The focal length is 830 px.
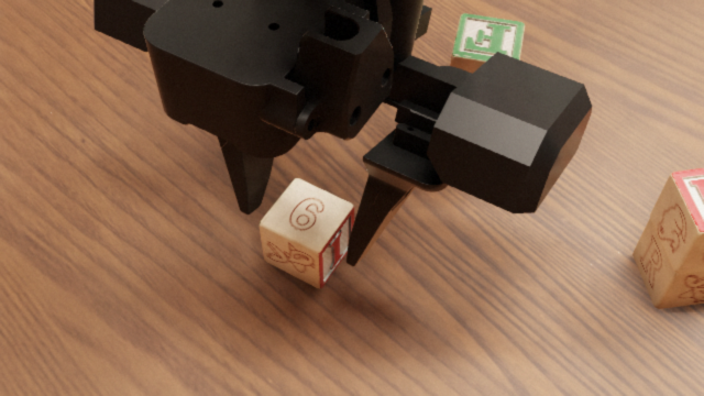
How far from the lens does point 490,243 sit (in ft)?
1.25

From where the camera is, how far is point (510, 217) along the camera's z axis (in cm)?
39.1

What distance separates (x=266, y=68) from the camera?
23.1cm

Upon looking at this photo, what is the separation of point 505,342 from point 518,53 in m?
0.13

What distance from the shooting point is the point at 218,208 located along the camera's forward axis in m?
0.39

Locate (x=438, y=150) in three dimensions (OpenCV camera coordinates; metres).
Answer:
(0.028, -0.016, 0.271)

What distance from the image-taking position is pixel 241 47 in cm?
23.6

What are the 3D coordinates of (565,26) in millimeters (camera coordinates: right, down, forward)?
(121, -96, 471)

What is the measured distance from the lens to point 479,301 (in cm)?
36.4

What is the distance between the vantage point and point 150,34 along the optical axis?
0.24 meters

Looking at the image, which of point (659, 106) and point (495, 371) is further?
point (659, 106)

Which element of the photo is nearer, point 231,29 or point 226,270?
point 231,29

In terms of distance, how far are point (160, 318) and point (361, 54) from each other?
18.5cm

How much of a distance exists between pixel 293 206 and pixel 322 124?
0.12m

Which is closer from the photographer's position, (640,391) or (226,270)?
(640,391)

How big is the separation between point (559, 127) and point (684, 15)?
256mm

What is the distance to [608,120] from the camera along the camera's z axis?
42.8 cm

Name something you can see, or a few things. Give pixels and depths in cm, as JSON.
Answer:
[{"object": "block", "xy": [659, 271], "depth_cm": 35.3}]
